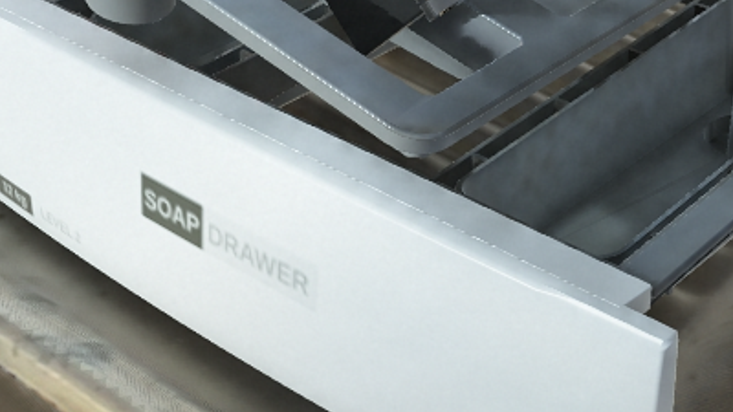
Seen from the camera, of the point at (46, 75) and the point at (700, 218) the further one is the point at (46, 75).
Depth-wise, the point at (207, 52) exceeds the point at (616, 370) by 18.9 centimeters.
The distance between the lens and the point at (132, 222) is 45.8 centimeters.
From the lens, the point at (215, 165) is about 42.1 centimeters away.
